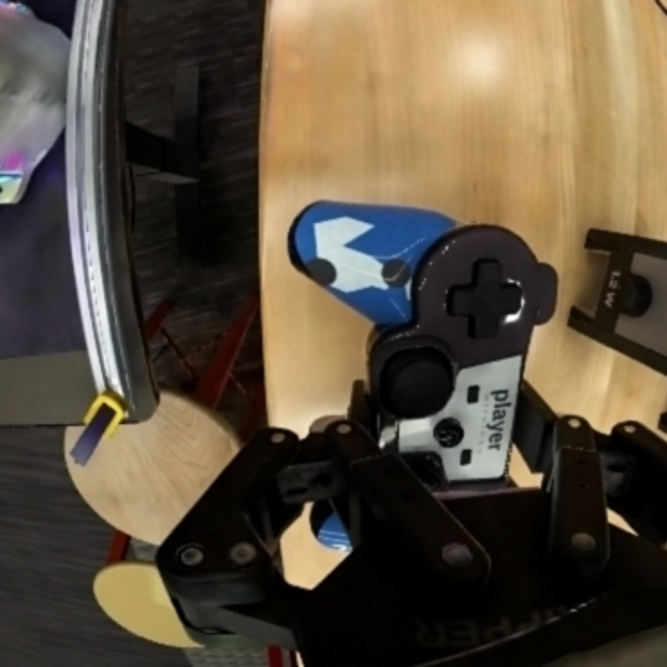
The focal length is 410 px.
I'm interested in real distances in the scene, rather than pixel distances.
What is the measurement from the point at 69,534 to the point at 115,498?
1288 millimetres

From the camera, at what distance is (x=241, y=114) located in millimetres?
1020

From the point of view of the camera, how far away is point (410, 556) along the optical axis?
2.60 inches

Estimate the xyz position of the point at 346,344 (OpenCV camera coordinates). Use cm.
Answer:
(0.7, 0.6, 22.4)

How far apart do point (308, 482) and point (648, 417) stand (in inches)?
12.14

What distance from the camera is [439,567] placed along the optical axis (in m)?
0.060

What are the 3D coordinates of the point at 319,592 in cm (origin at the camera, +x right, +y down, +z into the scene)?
(-0.3, 4.6, 6.3)

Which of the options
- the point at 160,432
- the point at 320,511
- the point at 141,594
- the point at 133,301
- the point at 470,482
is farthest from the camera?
the point at 141,594

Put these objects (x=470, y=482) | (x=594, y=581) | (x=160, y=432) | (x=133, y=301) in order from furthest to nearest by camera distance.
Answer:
(x=160, y=432) > (x=133, y=301) > (x=470, y=482) > (x=594, y=581)

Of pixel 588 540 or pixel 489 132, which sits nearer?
pixel 588 540

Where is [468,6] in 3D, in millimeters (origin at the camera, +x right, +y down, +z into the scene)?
(72, -182, 169)

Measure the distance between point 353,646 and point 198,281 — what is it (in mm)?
1190

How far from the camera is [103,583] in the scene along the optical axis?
66.9 cm

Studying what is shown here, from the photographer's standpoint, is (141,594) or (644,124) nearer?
(644,124)

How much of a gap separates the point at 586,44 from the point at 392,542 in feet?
0.931

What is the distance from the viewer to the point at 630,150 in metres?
0.199

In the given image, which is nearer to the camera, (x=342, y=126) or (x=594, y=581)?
(x=594, y=581)

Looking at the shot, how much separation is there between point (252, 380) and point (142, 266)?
1.590ft

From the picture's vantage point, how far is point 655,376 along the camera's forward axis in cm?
25.3

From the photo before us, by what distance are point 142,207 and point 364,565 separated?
121.8 cm

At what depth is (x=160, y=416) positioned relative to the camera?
0.561 metres

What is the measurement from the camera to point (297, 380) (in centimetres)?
22.8

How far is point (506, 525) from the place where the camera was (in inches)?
2.97
